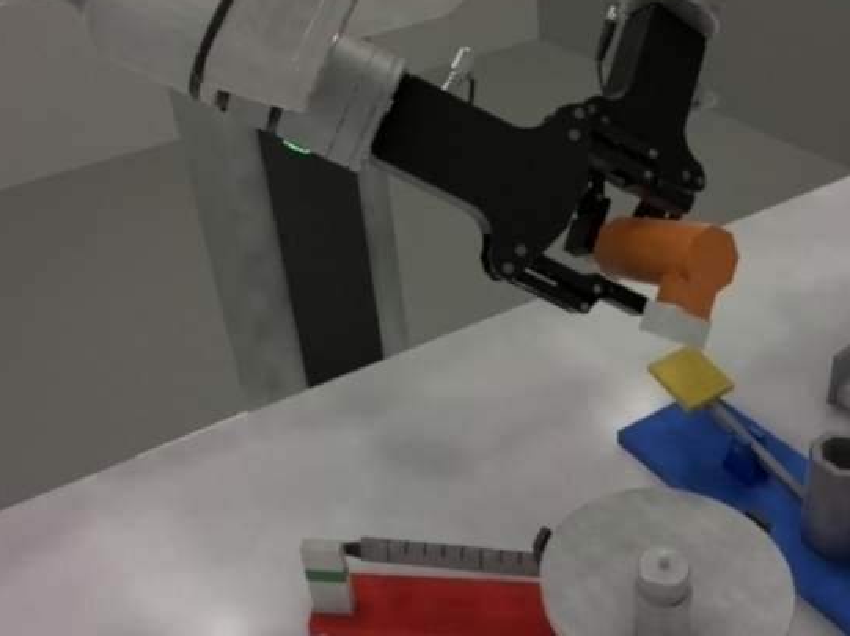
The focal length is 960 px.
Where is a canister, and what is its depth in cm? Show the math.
Position in the image: (662, 610)
Edges: (633, 591), (692, 591)
Size in pixels = 692 - 633 = 59 px
Actual size ~ 2.2 cm
Depth = focal length * actual size / size in pixels = 960 * 2.2 / 59 = 35.8 cm
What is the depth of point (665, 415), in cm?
63.9
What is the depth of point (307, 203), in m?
0.927
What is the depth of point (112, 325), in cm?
221.7
